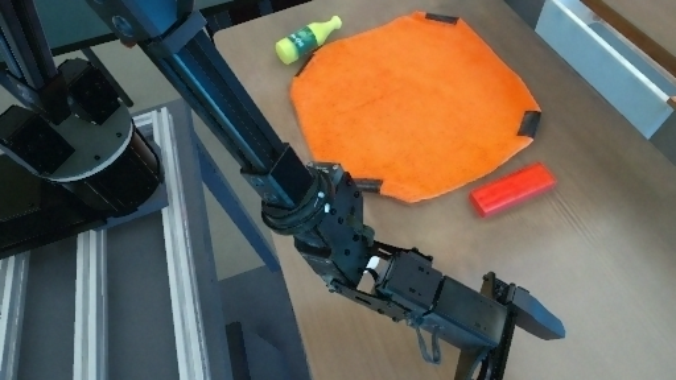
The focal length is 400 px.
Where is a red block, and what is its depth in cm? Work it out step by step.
Pixel: (514, 184)
Opposite edges: (474, 205), (550, 173)
Size in the image = √((550 − 474)² + (205 − 173)²) = 82 px
Actual size ≈ 8.9 cm
Depth = focal length × actual size / size in the image = 400 × 8.9 / 82 = 43.4 cm
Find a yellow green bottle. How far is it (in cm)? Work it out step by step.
Pixel: (301, 42)
Opposite edges: (278, 56), (340, 19)
Size in the image = √((340 − 278)² + (56 − 19)²) = 72 px
Actual size ≈ 10.7 cm
Depth = focal length × actual size / size in the image = 400 × 10.7 / 72 = 59.4 cm
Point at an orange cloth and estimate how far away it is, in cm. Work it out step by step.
Pixel: (437, 135)
Opposite edges: (309, 147), (513, 72)
Size in the image = √((513 − 309)² + (147 − 72)²) = 217 px
Actual size ≈ 28.1 cm
Depth = focal length × actual size / size in the image = 400 × 28.1 / 217 = 51.8 cm
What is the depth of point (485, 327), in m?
0.257
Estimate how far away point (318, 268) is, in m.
0.283
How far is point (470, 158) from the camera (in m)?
0.455
